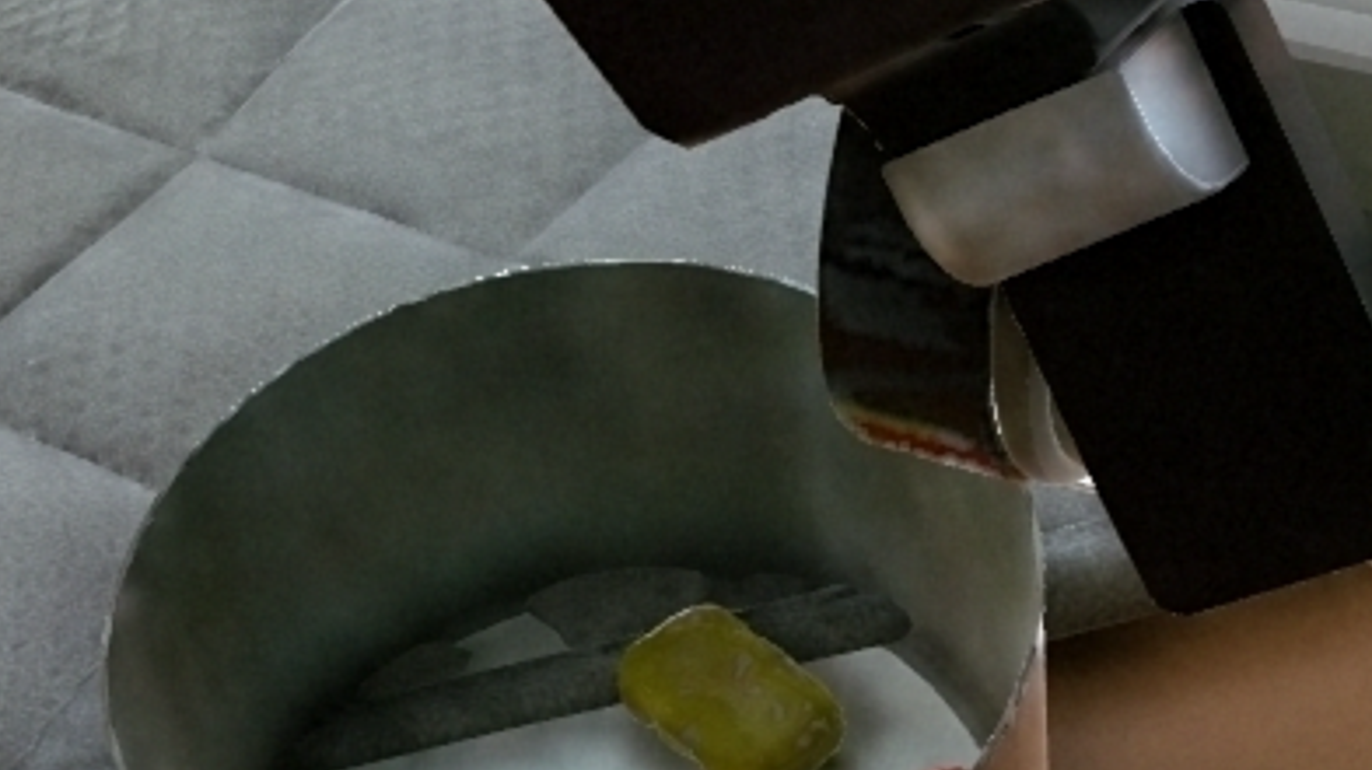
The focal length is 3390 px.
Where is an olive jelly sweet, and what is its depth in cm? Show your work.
Position in the image: (705, 677)
Endpoints: (687, 755), (776, 644)
Apparent size = sqrt((776 - 687)^2 + (755 - 644)^2) = 142 px
Physical size: about 1.5 cm
Distance = focal length * physical size / apparent size = 3390 * 1.5 / 142 = 35.8 cm
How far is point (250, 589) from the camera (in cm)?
33.1
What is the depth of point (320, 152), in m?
0.420
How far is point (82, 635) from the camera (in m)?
0.363
